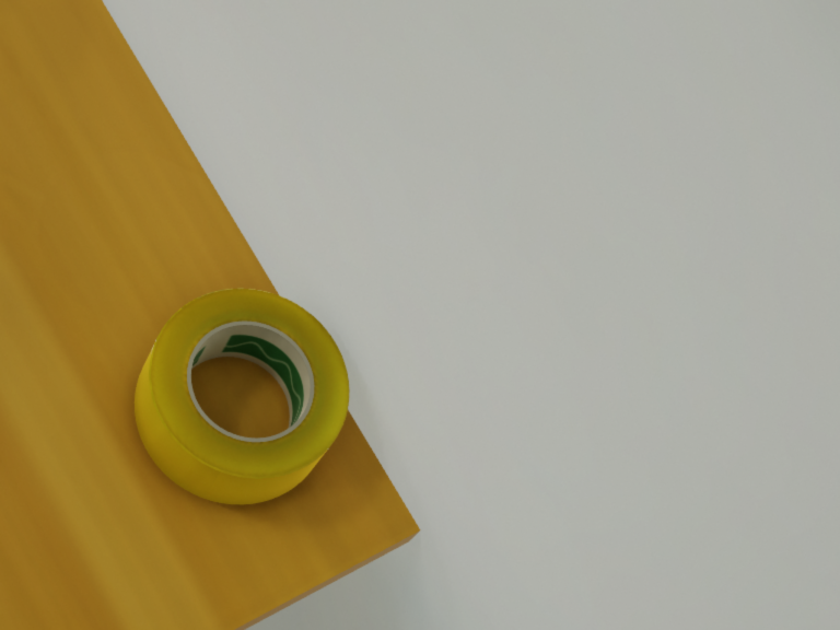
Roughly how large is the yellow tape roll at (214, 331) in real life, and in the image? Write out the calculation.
Real size ~ 13.9 cm
Edges: (193, 494), (290, 300)
Size in pixels = sqrt((290 - 193)**2 + (494 - 300)**2) = 217 px
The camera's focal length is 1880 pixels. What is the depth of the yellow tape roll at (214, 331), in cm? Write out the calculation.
Distance from the camera = focal length * real size / size in pixels = 1880 * 13.9 / 217 = 120.4 cm
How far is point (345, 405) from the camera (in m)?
1.201
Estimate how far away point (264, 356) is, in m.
1.238
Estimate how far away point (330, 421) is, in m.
1.193
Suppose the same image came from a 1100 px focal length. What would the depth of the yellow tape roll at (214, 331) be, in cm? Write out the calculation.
Distance from the camera = focal length * real size / size in pixels = 1100 * 13.9 / 217 = 70.5 cm
